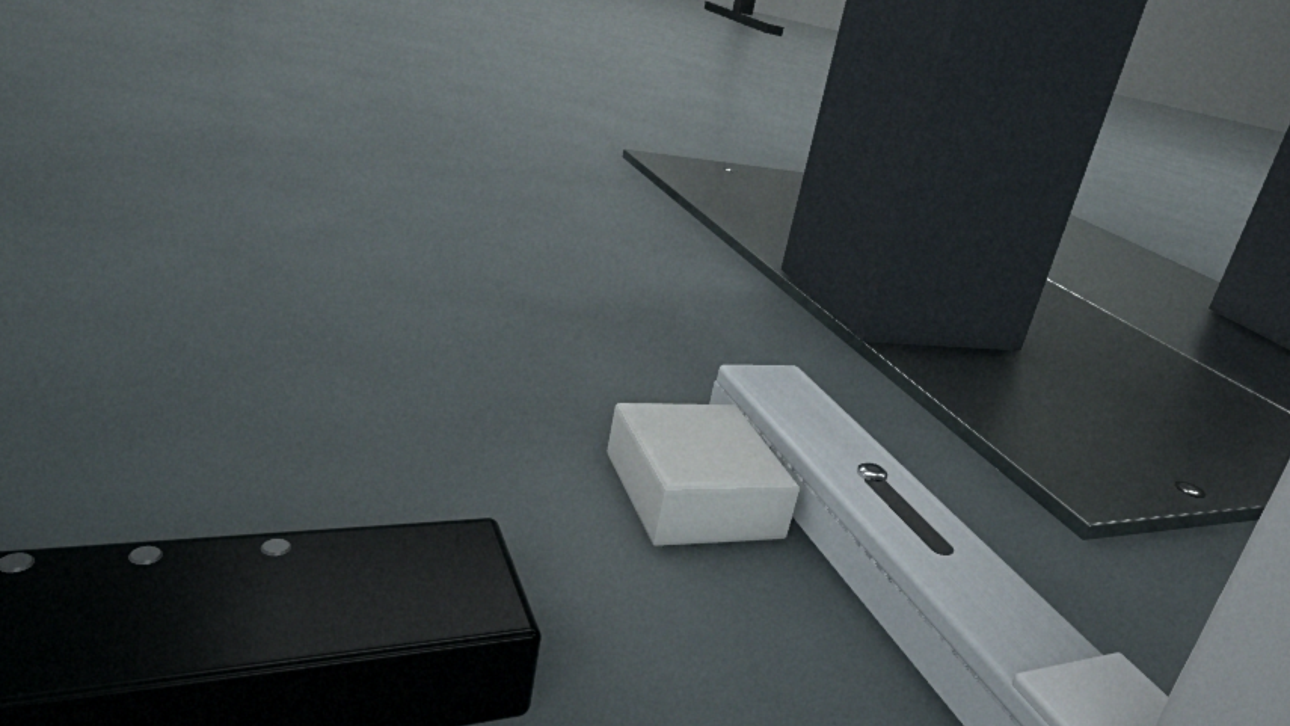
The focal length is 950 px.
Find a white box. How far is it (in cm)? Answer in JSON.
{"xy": [699, 446], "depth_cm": 41.9}
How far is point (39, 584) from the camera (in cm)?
25.6
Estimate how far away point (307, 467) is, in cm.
39.1
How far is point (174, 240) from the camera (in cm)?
56.8
